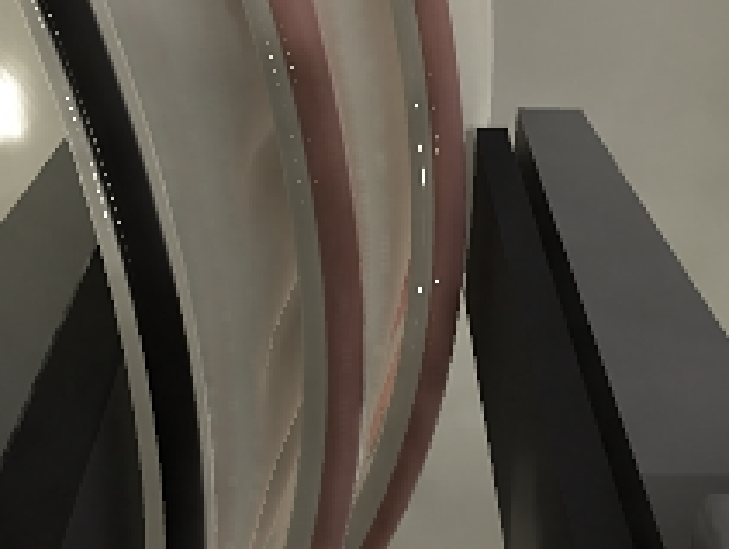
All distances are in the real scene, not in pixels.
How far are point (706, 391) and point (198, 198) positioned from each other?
2.2 centimetres

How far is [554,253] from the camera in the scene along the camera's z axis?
6.5 centimetres

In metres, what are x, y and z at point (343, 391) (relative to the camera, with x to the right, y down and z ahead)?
(-0.001, 0.006, 0.061)

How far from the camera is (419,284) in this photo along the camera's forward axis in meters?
0.07

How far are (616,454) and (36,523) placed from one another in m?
0.02

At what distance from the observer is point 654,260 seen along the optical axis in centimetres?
6.1

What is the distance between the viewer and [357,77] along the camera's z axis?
0.06 m

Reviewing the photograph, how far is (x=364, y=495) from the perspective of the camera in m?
0.08

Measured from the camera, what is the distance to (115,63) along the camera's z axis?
0.05 meters

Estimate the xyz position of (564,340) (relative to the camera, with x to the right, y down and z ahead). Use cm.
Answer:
(0.9, 0.3, 5.6)

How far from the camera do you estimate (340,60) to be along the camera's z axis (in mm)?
58

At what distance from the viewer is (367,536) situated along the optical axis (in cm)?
8.3

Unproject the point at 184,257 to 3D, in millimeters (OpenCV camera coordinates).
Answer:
(-7, -1, 50)

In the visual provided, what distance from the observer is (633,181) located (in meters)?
0.16
